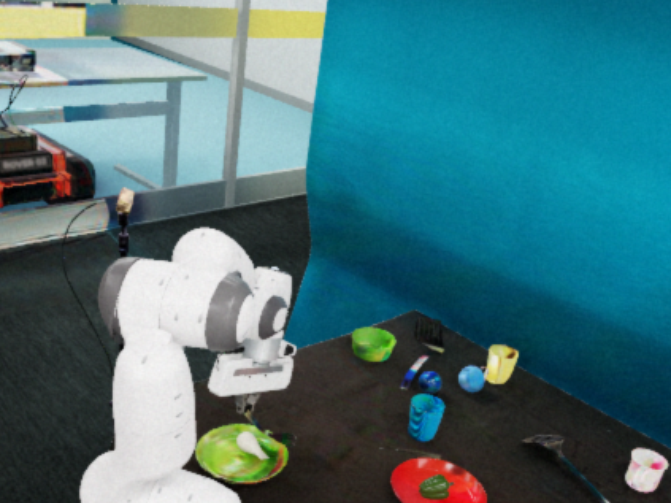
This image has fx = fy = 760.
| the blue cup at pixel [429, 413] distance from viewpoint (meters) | 1.64 |
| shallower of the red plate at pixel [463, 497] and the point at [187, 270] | point at [187, 270] |
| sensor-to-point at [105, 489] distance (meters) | 1.10 |
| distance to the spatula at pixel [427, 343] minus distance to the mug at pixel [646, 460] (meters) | 0.45 |
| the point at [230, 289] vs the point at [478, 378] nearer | point at [230, 289] |
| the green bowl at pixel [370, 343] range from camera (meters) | 2.06 |
